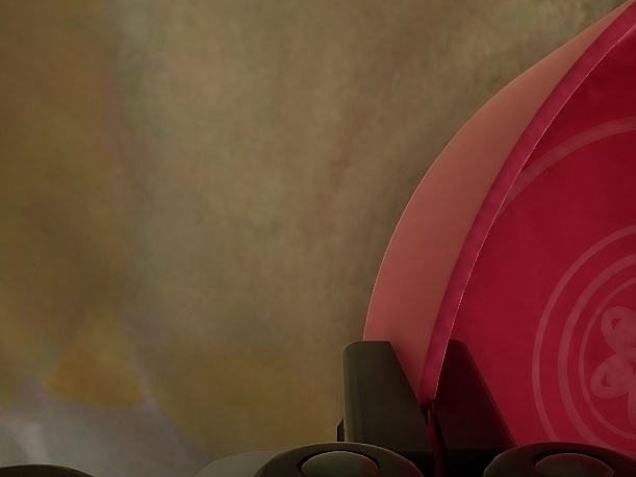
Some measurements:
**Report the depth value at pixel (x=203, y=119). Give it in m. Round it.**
~0.15 metres

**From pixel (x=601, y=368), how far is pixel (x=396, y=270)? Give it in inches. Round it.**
~2 inches

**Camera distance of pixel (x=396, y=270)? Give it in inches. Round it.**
~4 inches

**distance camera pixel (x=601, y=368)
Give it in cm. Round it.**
~14 centimetres

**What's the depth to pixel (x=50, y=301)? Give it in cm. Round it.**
~17 centimetres

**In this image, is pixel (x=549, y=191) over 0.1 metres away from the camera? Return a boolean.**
True

